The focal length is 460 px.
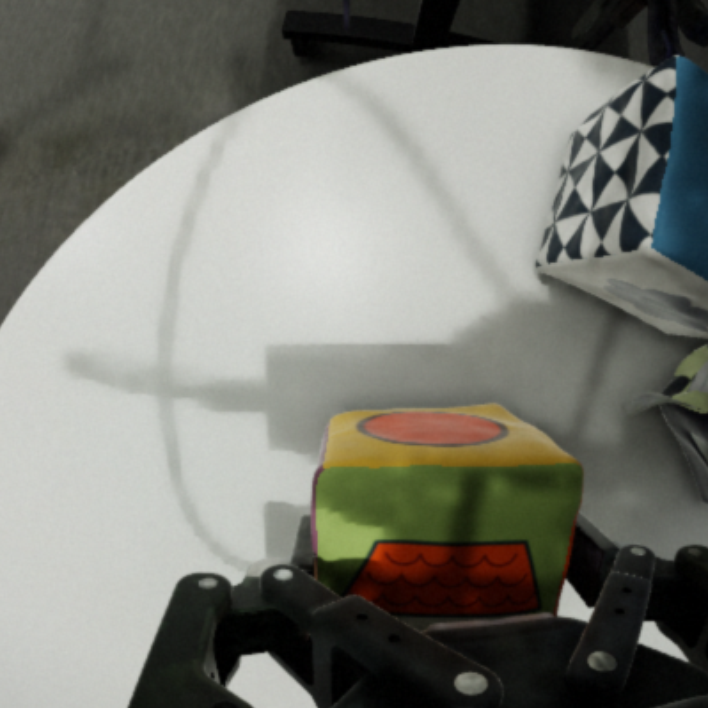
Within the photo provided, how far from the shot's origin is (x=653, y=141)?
11.0 cm

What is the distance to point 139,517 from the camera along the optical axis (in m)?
0.197

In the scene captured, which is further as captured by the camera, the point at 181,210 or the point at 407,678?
the point at 181,210

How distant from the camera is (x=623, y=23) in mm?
272

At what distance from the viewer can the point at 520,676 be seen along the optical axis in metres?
0.067

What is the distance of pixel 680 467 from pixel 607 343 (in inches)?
3.37

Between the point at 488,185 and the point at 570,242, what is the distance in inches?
1.95

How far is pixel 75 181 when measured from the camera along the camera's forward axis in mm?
890

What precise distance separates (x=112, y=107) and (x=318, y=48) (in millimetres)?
495

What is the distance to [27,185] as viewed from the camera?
0.887 m

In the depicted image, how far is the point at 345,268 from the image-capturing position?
0.618ft

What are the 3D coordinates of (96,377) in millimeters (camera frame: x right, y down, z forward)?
(-120, 9, 191)

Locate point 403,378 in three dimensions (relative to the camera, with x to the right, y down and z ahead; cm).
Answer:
(2.1, 1.0, 19.2)

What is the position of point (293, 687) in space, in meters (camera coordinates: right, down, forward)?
(-0.032, 0.185, 0.207)

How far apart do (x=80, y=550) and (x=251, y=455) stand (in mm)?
117

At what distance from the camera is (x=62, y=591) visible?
20.1cm

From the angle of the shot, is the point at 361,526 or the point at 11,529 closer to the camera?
the point at 361,526

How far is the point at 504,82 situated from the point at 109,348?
0.220 meters

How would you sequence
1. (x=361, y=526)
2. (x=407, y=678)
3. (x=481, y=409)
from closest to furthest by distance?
(x=407, y=678) < (x=361, y=526) < (x=481, y=409)

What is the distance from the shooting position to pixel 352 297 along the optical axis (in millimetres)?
189

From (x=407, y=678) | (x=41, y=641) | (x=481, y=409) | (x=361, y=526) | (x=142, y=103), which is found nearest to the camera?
(x=407, y=678)

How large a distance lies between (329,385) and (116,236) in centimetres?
11.9

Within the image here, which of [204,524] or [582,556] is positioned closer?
[582,556]
